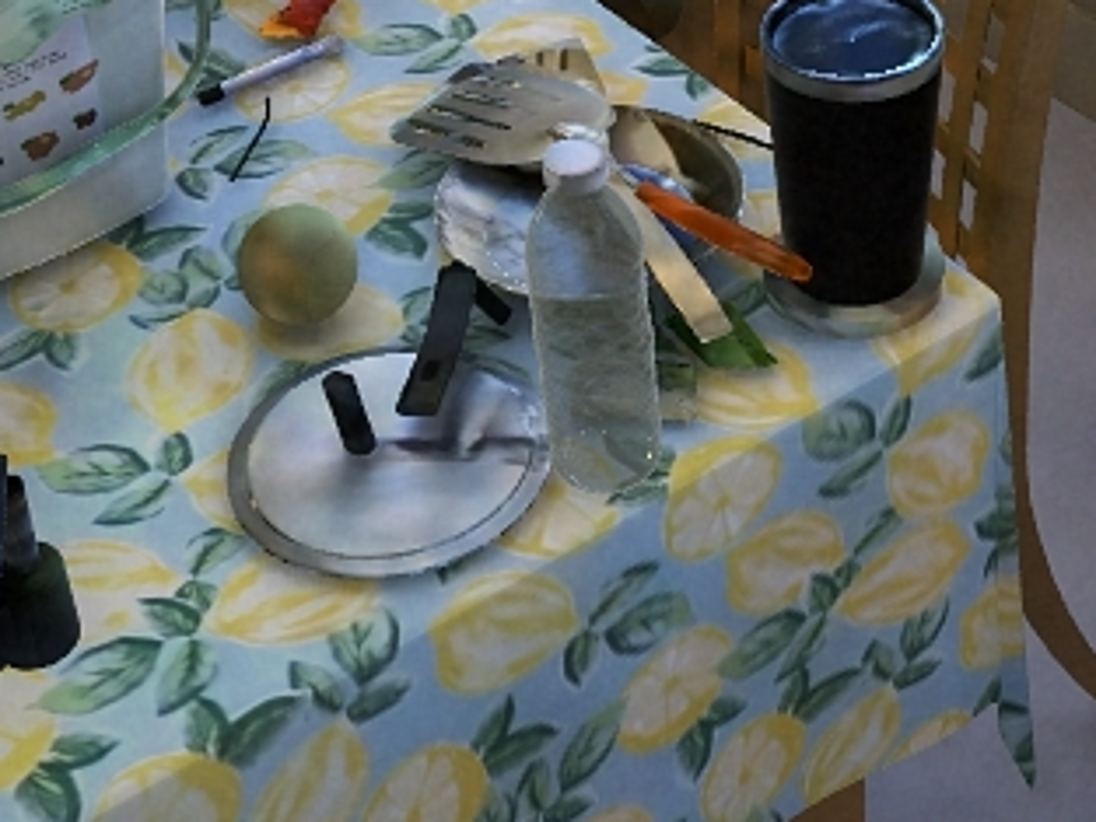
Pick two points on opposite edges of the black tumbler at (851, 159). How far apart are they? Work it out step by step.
Physical span ≈ 8.2 cm
Edges: (773, 159), (934, 159)
Span in the image = 934 - 773 = 161 px
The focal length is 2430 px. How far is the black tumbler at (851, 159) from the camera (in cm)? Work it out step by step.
Depth = focal length * physical span / span in the image = 2430 * 8.2 / 161 = 123.8 cm
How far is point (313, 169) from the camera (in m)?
1.430
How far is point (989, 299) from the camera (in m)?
1.295
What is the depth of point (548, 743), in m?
1.220
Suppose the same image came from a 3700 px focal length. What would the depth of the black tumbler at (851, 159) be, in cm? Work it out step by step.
Depth = focal length * physical span / span in the image = 3700 * 8.2 / 161 = 188.4 cm
